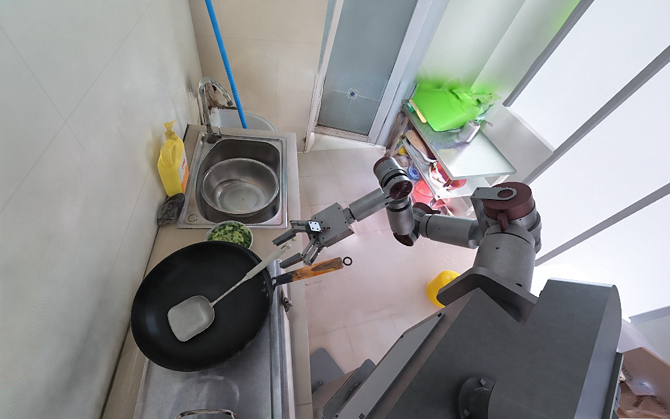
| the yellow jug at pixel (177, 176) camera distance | 39.1 in |
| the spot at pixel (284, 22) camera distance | 60.2 in |
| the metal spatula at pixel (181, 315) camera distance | 27.9 in |
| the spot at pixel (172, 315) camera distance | 27.6 in |
